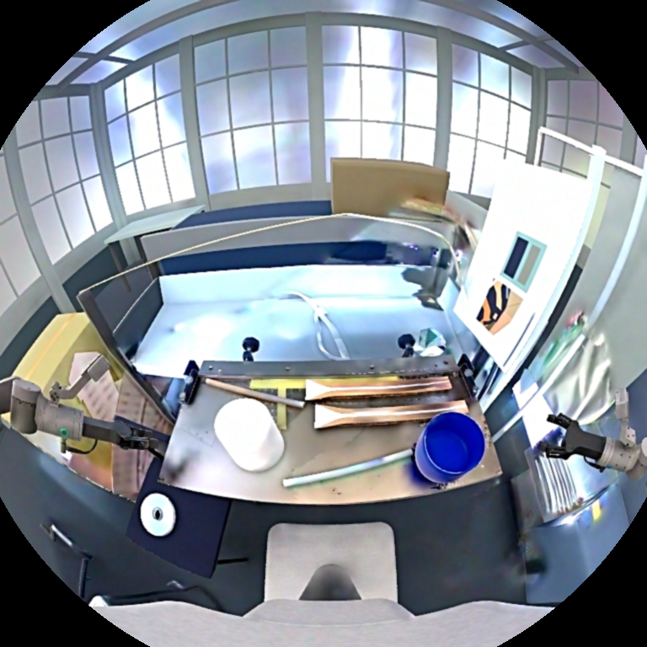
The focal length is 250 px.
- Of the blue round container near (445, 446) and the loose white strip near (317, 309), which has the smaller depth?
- The blue round container.
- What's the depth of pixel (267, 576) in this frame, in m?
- 0.568m.
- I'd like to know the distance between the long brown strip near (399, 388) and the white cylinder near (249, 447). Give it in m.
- 0.319m.
